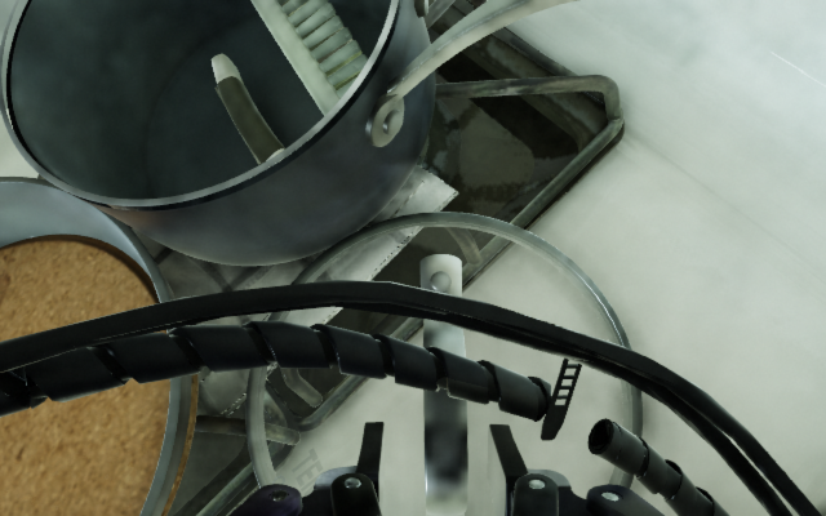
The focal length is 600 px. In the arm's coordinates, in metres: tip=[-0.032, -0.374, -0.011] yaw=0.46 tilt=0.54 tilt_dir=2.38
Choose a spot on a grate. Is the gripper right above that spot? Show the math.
Grate: pixel (214, 510)
Going straight down, the gripper lands at: (449, 449)
Offset right in the image ≈ -0.114 m
Offset up in the image ≈ -0.026 m
Image right, in the arm's axes = (cos(yaw), sin(yaw)) = (cos(0.46), sin(0.46)) = (0.896, 0.444)
Image up, in the arm's axes = (-sin(yaw), cos(yaw)) = (-0.444, 0.896)
Move = offset right × image right + offset up × image up = -0.114 × (0.896, 0.444) + (-0.026) × (-0.444, 0.896) = (-0.091, -0.074) m
New position = tip + move = (-0.032, -0.374) + (-0.091, -0.074) = (-0.123, -0.448) m
Distance to move = √((-0.091)² + (-0.074)²) = 0.117 m
Lined up (within 0.02 m)? 0.117 ≥ 0.02, so no
